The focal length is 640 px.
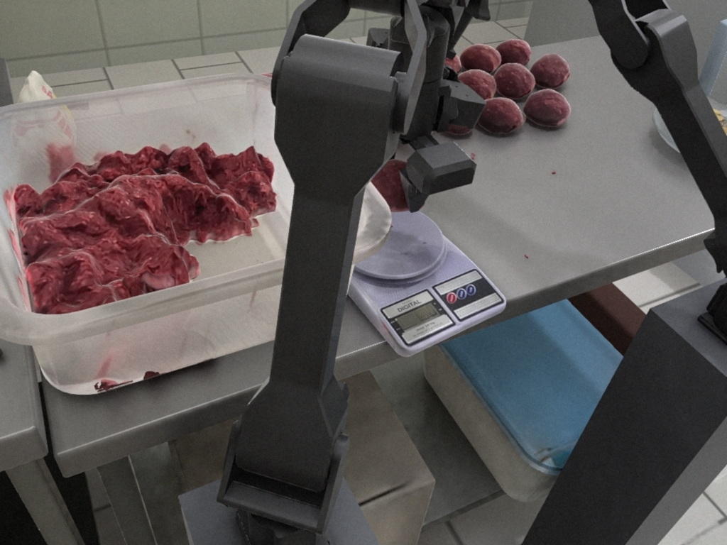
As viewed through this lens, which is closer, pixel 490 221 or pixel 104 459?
pixel 104 459

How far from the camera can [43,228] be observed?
68.7 centimetres

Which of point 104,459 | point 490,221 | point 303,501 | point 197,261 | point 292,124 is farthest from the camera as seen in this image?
point 490,221

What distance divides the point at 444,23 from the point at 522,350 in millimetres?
829

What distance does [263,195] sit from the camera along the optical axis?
85.2 cm

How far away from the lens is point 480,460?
4.436 feet

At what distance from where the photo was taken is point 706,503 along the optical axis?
5.184ft

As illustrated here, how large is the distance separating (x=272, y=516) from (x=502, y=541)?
1.150 meters

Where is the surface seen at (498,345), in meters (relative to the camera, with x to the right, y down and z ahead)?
(0.270, 0.148, 1.293)

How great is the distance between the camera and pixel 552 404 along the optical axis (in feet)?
3.926

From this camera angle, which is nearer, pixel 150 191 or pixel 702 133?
pixel 702 133

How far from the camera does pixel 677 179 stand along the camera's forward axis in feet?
3.296

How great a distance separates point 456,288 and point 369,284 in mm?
102

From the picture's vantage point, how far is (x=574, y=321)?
4.460 ft

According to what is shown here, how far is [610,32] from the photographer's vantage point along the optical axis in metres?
0.680

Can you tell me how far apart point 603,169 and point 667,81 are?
0.342 meters

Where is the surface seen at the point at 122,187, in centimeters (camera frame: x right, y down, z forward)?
(-27.8, -9.8, 74.3)
